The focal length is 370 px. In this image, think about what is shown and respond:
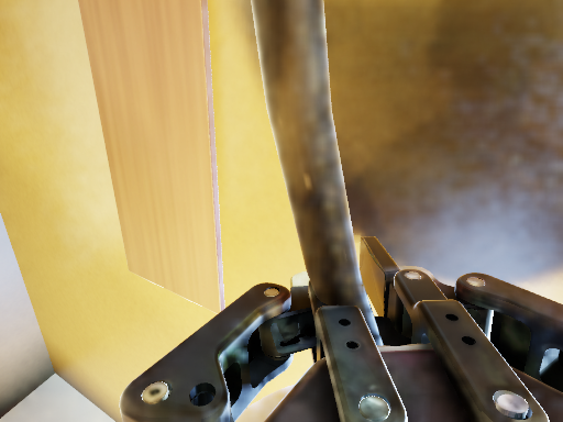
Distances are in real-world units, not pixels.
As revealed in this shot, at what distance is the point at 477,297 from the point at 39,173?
77.4 cm

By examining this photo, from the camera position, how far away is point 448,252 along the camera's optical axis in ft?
1.067

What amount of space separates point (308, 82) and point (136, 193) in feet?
1.614

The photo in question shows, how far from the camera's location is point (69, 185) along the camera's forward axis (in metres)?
0.643

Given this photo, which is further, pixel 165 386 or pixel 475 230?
pixel 475 230

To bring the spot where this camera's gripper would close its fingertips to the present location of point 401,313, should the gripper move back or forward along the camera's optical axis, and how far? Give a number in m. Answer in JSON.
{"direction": "back", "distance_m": 0.045}

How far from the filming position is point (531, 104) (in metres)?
0.256

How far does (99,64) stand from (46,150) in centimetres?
25.9

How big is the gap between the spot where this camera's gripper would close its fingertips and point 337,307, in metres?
0.071

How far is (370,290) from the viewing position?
0.512 ft

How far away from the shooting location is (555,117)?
0.252 metres

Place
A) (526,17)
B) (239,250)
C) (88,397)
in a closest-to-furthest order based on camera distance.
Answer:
1. (526,17)
2. (239,250)
3. (88,397)

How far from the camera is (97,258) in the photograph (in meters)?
0.686

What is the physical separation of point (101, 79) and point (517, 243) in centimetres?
49.7

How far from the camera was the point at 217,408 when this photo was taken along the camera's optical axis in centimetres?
7.7

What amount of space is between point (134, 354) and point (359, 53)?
706 millimetres

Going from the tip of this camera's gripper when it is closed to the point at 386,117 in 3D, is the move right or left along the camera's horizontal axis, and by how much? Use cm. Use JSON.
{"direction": "right", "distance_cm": 5.9}

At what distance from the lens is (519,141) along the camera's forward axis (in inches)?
10.54

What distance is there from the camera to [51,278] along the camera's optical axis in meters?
0.842

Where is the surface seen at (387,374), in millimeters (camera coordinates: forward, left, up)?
(78, -22, -34)

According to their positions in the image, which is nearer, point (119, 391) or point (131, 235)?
point (131, 235)

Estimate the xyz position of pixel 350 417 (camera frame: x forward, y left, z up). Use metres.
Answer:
(0.068, -0.013, -0.038)

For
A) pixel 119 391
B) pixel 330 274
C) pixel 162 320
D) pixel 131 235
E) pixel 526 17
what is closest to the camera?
pixel 330 274

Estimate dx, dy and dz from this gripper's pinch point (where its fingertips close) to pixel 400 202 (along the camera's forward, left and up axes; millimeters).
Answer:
(162, -77, 29)

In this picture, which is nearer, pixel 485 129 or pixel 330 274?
pixel 330 274

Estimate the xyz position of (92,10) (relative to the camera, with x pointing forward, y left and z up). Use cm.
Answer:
(44.2, 22.4, 23.9)

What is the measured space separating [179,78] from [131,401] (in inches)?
15.13
